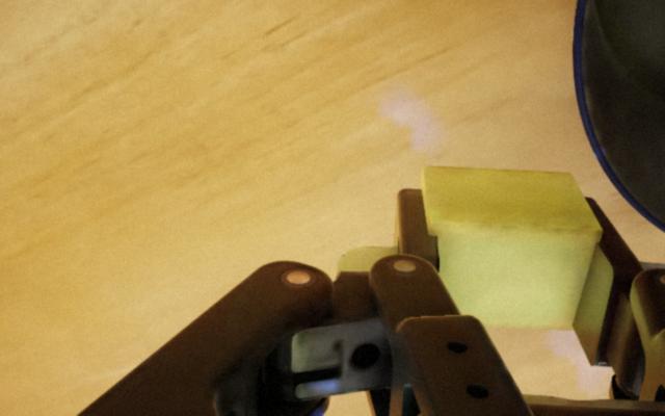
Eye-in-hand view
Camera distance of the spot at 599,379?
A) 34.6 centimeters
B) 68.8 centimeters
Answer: A)
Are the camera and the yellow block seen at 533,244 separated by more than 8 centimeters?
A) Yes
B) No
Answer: A)
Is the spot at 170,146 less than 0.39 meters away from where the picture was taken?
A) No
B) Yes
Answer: B)
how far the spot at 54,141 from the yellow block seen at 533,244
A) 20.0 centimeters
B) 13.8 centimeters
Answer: A)
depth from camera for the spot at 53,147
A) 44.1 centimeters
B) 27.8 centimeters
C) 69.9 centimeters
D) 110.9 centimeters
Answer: B)
